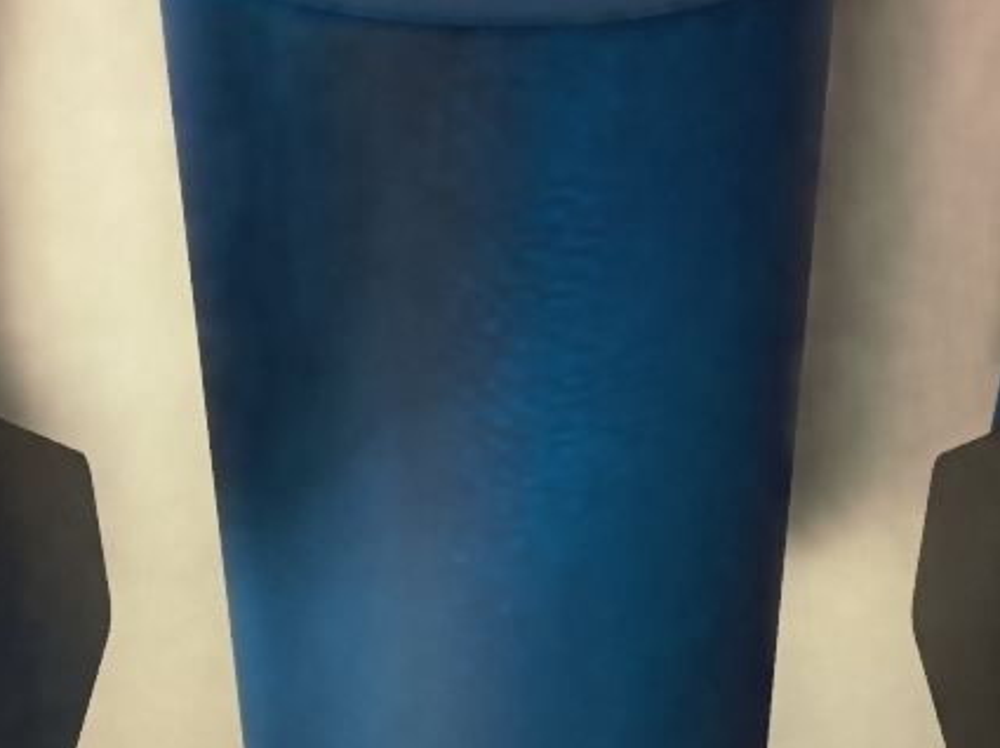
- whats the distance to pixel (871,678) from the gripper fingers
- Roughly 47 millimetres.
